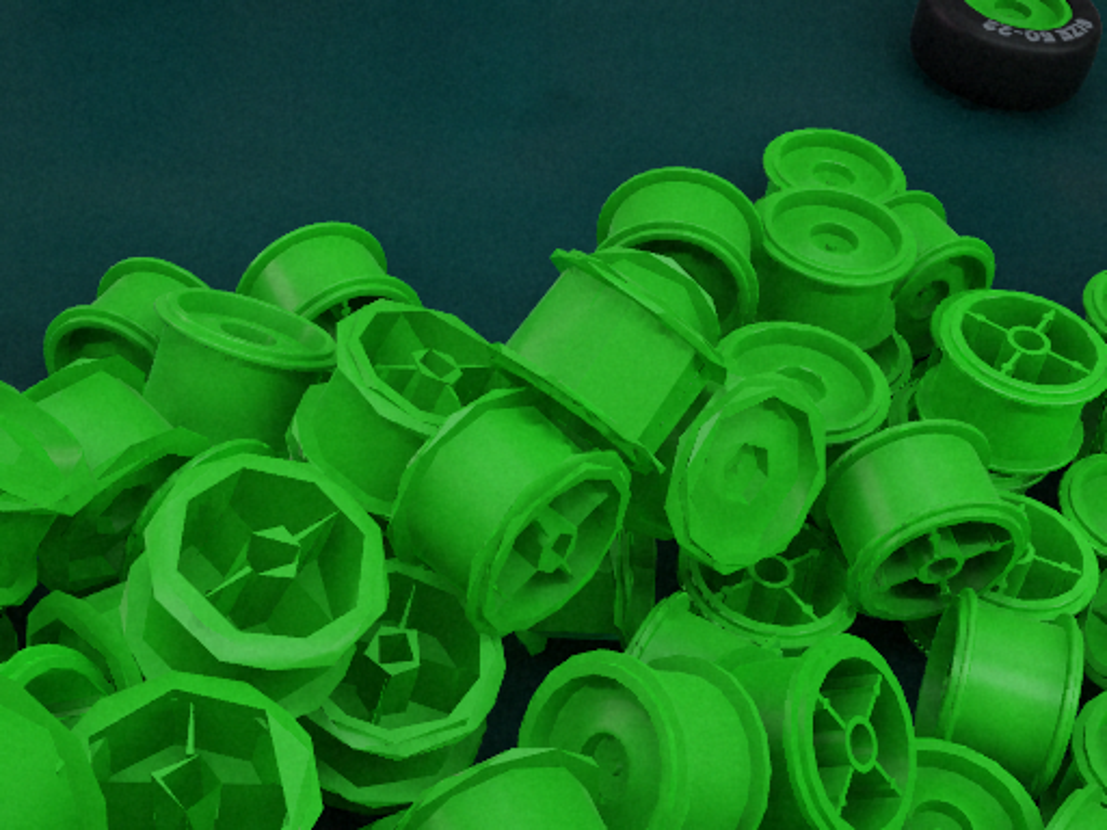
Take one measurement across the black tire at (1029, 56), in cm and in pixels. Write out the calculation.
Real span ~ 4.9 cm
Edges: (912, 56), (1096, 56)
Span in pixels = 1096 - 912 = 184 px
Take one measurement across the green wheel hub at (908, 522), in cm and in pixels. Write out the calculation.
Real span ~ 2.8 cm
Edges: (843, 552), (991, 486)
Span in pixels = sqrt((991 - 843)**2 + (552 - 486)**2) = 162 px
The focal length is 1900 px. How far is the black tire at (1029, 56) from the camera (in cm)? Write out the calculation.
Distance from the camera = focal length * real span / span in pixels = 1900 * 4.9 / 184 = 50.6 cm
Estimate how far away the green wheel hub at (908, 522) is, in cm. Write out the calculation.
Distance from the camera = focal length * real span / span in pixels = 1900 * 2.8 / 162 = 32.8 cm
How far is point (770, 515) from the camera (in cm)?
32.4
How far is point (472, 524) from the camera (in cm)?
28.3
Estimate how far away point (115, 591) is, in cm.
28.6
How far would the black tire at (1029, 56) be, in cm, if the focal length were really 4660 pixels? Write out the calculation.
Distance from the camera = focal length * real span / span in pixels = 4660 * 4.9 / 184 = 124.1 cm
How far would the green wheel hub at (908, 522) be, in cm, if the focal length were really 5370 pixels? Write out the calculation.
Distance from the camera = focal length * real span / span in pixels = 5370 * 2.8 / 162 = 92.8 cm
